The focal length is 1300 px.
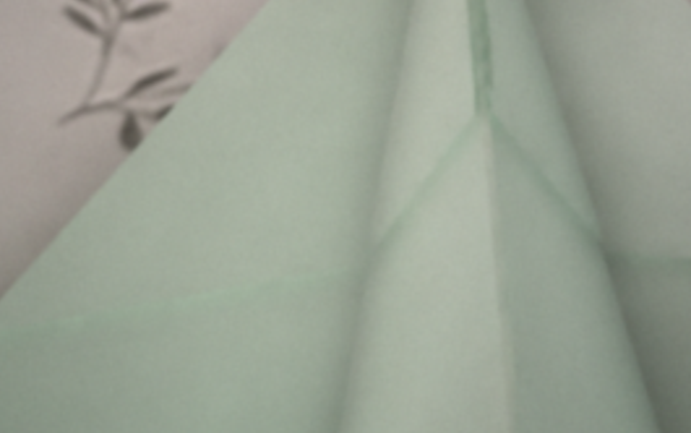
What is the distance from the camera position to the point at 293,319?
0.185 meters

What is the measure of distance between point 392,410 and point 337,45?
6.9cm

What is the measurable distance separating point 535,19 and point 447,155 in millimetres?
43

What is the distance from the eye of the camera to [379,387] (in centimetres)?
17.0

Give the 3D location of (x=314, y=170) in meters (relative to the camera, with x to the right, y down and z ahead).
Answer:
(-0.005, -0.007, 0.196)

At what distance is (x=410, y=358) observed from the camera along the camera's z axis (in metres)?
0.164

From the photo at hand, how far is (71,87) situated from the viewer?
21.2cm

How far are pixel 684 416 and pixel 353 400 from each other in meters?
0.045

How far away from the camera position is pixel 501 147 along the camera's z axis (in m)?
0.172

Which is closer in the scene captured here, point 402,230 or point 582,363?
point 582,363

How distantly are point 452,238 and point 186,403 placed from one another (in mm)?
43

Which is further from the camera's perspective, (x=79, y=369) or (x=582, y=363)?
(x=79, y=369)

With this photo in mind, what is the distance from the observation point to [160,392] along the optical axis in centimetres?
17.9

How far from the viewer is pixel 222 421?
0.177 m

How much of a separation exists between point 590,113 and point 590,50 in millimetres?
12

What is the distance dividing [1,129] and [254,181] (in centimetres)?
4.3

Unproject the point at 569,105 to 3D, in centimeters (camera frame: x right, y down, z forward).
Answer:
(3.5, -1.7, 20.0)

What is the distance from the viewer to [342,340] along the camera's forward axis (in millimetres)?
184

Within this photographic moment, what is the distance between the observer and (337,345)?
0.601 ft

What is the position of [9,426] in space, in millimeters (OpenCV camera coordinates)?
(-44, 27, 176)
